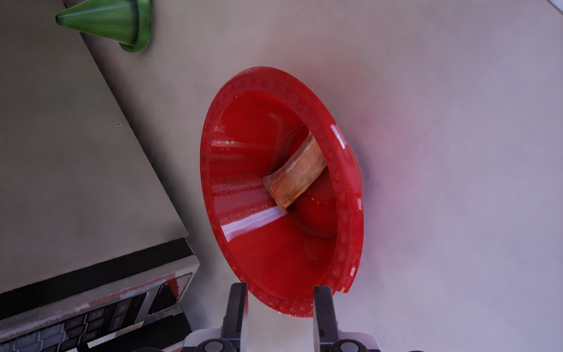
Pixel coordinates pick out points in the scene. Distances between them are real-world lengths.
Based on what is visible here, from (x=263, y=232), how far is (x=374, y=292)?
0.283ft

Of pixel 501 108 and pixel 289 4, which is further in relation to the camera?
pixel 289 4

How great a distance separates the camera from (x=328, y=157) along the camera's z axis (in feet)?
0.825

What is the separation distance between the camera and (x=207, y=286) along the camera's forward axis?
491 mm

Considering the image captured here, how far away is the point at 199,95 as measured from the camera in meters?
0.435

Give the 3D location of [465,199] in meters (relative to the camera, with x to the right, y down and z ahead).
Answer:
(0.091, 0.012, 0.253)

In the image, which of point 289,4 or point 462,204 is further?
point 289,4

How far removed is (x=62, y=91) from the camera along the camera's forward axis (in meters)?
0.495

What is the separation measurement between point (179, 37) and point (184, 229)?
0.549 feet

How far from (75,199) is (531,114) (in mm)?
350

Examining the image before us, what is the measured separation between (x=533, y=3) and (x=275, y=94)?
12.8cm

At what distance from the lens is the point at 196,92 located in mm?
437

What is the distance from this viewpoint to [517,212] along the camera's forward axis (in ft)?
0.765

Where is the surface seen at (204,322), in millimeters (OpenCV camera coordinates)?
(-78, 147, 512)

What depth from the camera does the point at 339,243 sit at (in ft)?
0.849

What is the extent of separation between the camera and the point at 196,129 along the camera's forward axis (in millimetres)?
449

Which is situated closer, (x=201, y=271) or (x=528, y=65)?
(x=528, y=65)
